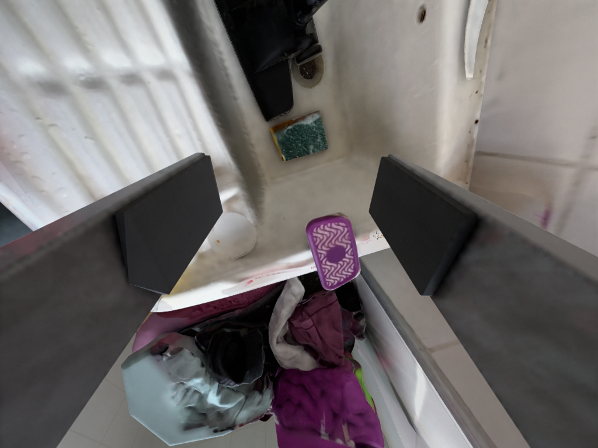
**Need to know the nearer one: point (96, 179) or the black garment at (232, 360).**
point (96, 179)

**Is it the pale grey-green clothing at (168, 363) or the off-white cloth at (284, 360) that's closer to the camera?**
pale grey-green clothing

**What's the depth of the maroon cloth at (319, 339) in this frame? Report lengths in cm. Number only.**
40.6

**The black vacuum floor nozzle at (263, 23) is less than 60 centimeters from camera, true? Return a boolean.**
true

